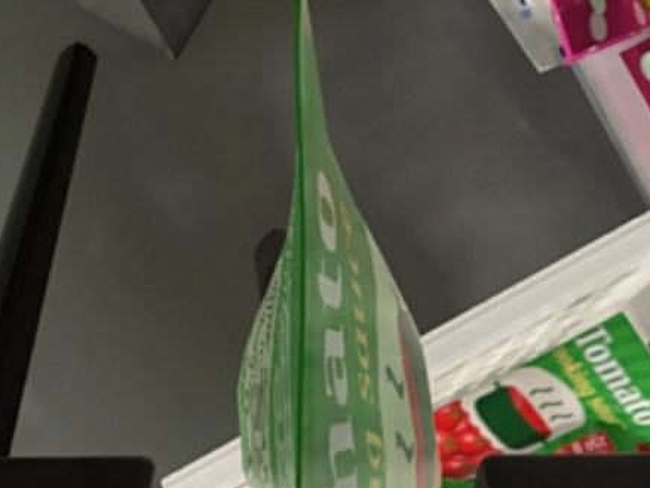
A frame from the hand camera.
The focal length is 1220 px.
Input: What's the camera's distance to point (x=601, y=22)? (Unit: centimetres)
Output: That's 98.1 cm.
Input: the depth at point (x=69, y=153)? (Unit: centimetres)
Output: Depth: 109.7 cm.
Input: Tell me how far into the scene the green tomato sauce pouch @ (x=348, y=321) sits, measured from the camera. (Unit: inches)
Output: Around 6.5 in.
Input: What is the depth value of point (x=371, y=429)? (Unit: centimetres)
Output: I'd say 17.2 cm.
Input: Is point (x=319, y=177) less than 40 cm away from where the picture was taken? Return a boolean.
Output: true
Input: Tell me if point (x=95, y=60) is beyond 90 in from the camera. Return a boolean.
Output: false
